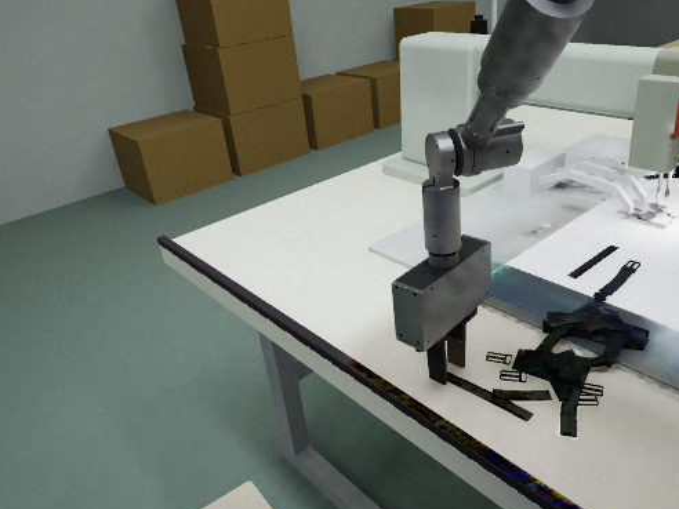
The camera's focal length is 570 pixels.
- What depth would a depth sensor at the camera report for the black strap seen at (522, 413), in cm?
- 69.2 centimeters
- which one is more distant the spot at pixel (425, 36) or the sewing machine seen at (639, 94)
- the spot at pixel (425, 36)
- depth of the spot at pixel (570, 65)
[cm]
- 105.4 centimeters
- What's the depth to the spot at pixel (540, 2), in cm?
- 40.3 centimeters
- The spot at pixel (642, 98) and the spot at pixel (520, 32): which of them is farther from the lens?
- the spot at pixel (642, 98)
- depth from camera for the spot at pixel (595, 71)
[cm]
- 102.0 centimeters
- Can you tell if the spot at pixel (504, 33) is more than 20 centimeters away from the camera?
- yes
